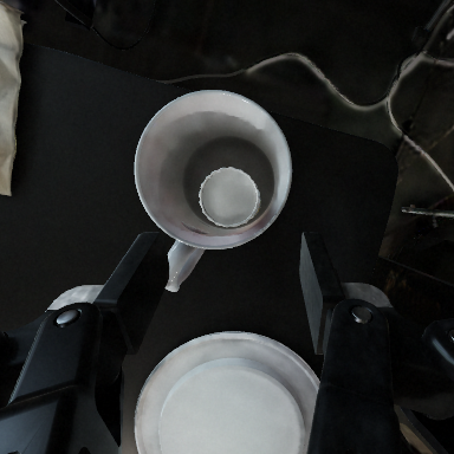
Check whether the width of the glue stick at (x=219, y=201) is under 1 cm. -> no
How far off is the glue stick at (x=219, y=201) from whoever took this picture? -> 13.6 cm
